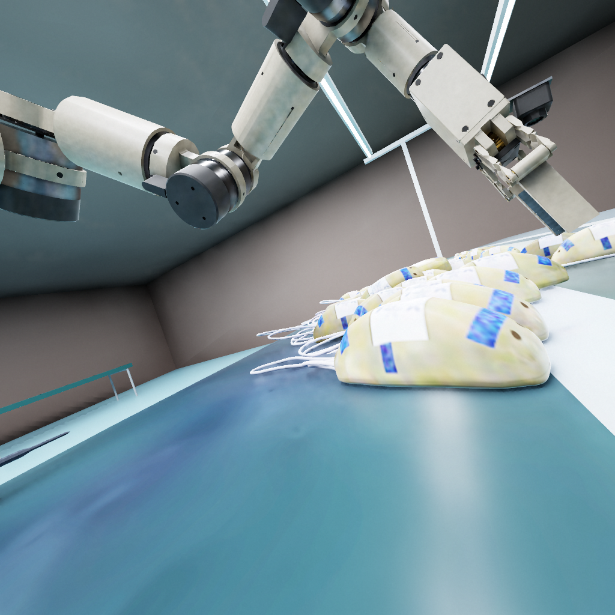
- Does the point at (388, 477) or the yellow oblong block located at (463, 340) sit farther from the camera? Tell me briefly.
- Looks like the yellow oblong block located at (463, 340).
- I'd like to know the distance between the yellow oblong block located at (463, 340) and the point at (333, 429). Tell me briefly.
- About 0.058 m apart.
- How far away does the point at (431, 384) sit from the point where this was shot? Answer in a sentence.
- The depth is 0.104 m.
